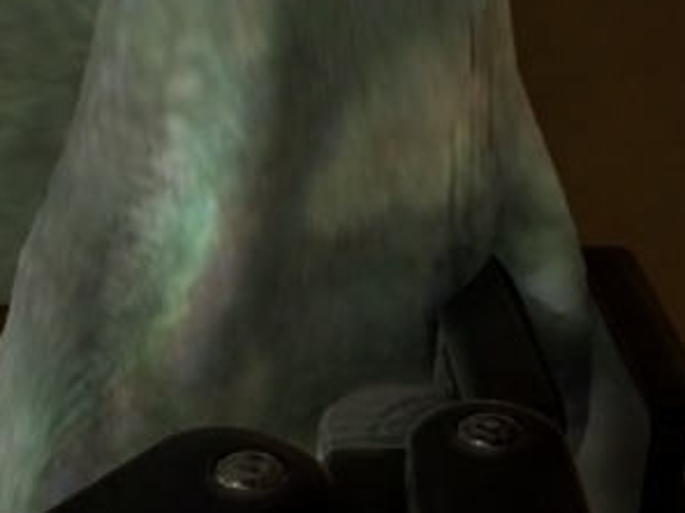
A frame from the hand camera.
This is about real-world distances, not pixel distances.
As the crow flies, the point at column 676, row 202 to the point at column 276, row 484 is 0.149 meters.
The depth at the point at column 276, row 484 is 0.118 meters.
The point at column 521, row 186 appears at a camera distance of 0.164 meters.
